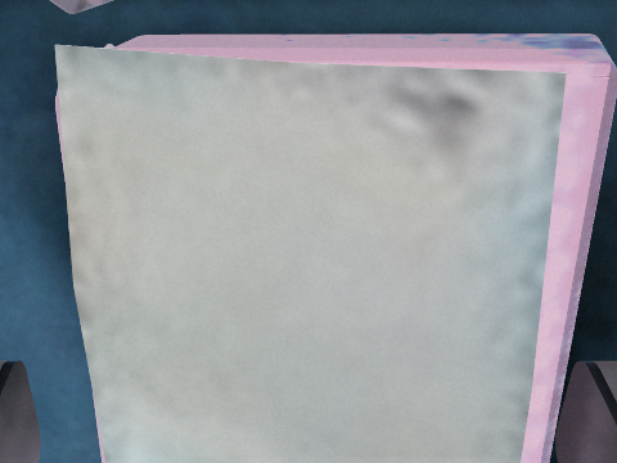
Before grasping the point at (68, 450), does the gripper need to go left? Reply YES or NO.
YES.

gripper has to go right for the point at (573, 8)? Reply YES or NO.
YES.

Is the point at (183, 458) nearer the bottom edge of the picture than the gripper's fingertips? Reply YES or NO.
YES.

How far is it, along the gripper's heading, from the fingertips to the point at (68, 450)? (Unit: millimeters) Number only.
29

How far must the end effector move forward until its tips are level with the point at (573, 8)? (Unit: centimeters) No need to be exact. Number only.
2

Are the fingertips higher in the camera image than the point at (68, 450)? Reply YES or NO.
YES.

